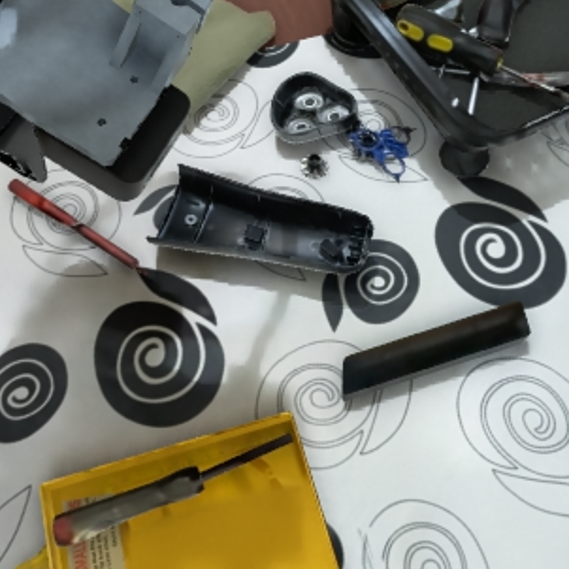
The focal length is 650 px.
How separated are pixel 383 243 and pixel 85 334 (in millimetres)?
177

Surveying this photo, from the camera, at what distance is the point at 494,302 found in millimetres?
364

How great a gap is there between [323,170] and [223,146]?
0.225 ft

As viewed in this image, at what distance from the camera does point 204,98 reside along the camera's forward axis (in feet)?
1.393

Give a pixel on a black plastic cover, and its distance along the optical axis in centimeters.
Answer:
(251,219), 38.8 centimeters

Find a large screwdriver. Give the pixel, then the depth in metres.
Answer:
[460, 46], 0.411 metres

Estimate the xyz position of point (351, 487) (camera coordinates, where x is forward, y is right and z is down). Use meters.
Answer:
(0.326, 0.032, 0.096)

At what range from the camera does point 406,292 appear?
36.8 centimetres

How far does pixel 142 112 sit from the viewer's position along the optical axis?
8.46 inches

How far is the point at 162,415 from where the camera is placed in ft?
1.128

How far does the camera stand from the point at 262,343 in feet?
1.176

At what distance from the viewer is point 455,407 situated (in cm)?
34.0

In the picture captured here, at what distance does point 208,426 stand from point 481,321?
0.153m

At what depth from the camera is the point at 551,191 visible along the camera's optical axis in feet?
1.291

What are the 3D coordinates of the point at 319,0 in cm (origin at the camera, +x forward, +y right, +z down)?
(47.4, 2.6, -21.5)

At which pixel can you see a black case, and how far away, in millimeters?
[456, 351], 341 millimeters

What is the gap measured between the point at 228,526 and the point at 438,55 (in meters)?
0.312
